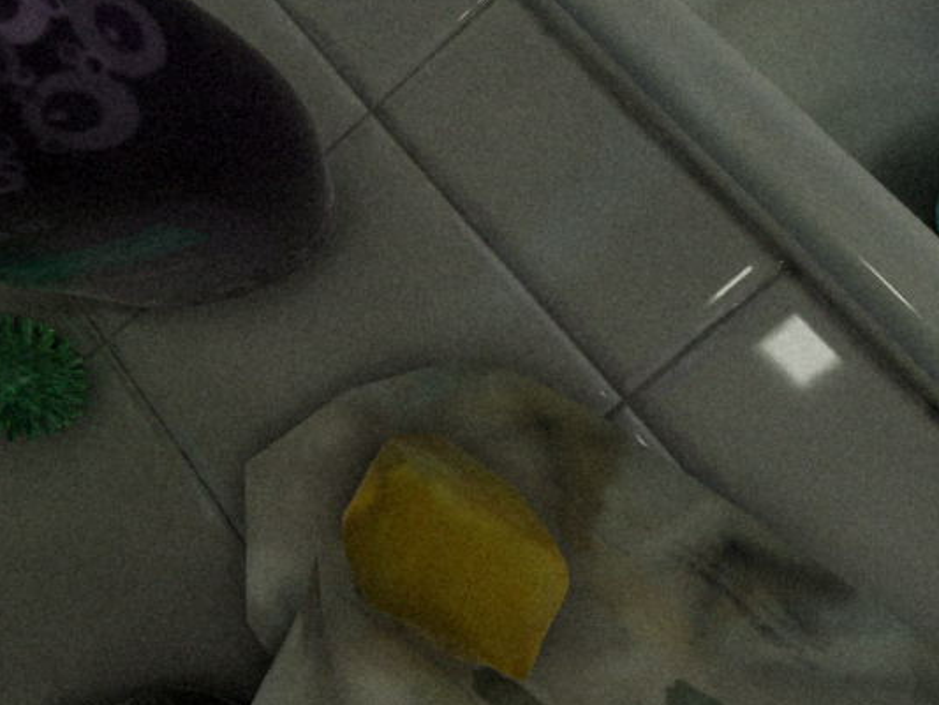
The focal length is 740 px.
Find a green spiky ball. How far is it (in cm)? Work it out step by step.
Position in the image: (39, 381)
Opposite edges: (4, 315), (13, 442)
Size in pixels = √((13 - 4)² + (442 - 315)²) = 127 px
True size ≈ 3.6 cm
Distance = focal length × true size / size in pixels = 740 × 3.6 / 127 = 21.0 cm
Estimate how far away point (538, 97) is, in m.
0.21
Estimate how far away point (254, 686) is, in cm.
20.7
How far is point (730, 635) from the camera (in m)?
0.17
